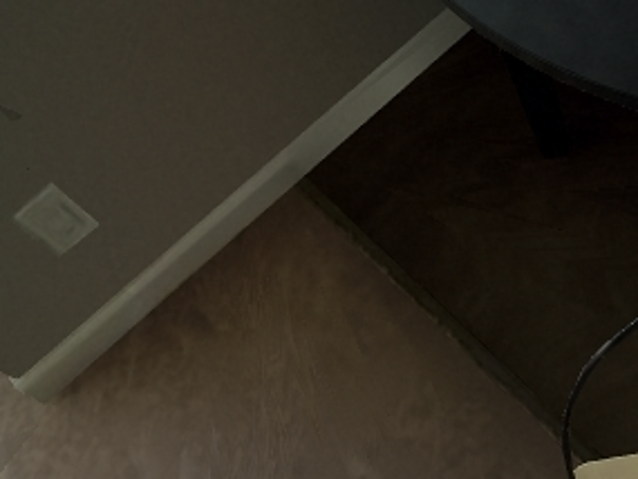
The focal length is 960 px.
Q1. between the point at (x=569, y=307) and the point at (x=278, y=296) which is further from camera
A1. point at (x=278, y=296)

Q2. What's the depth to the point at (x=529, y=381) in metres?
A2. 1.41

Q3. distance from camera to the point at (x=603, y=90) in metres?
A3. 0.72

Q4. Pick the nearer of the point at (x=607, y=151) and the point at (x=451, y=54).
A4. point at (x=607, y=151)

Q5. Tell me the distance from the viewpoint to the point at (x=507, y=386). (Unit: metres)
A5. 1.42

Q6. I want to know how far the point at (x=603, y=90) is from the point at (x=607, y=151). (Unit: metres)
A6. 0.87

